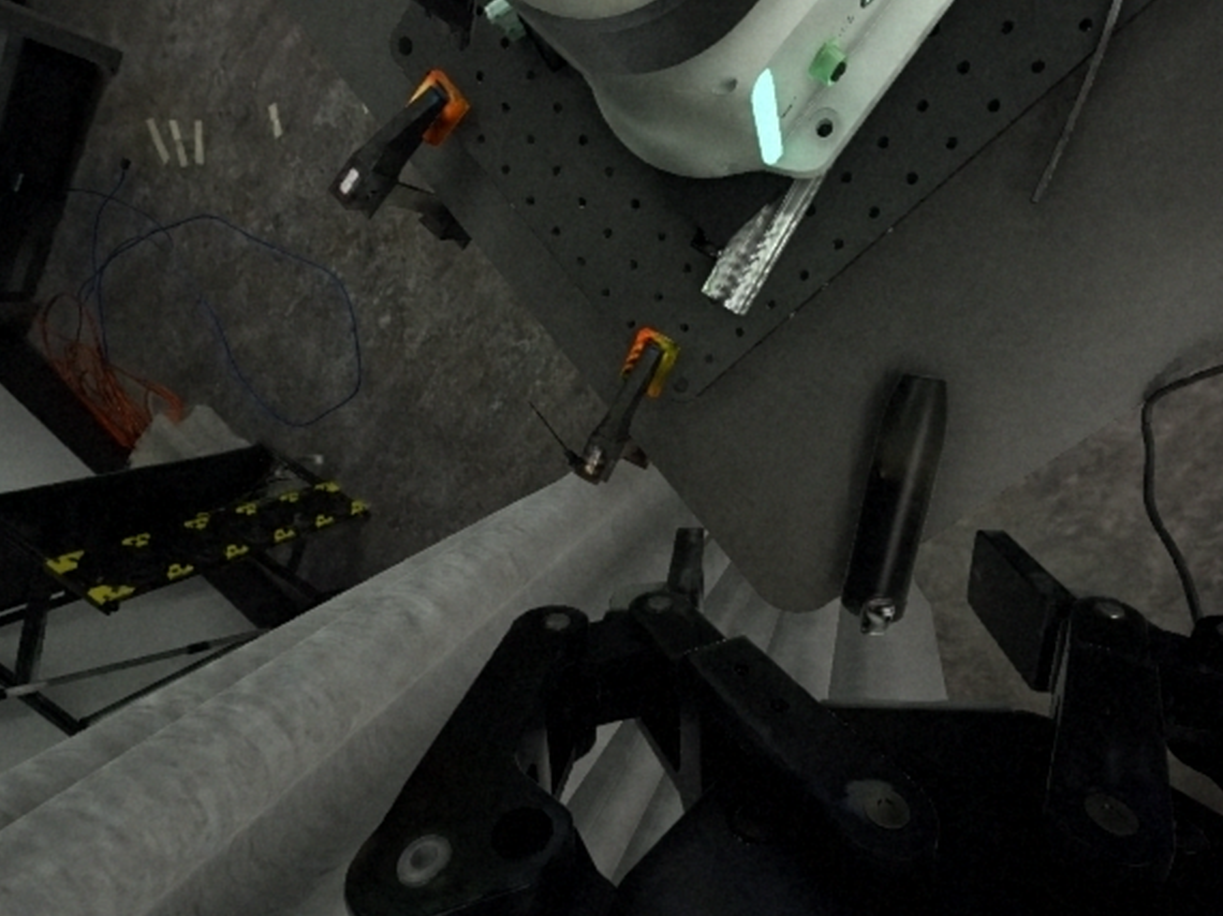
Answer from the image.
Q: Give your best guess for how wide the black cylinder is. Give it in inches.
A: 1.5 inches
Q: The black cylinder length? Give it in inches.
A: 6.0 inches
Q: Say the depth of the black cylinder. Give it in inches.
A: 13.5 inches
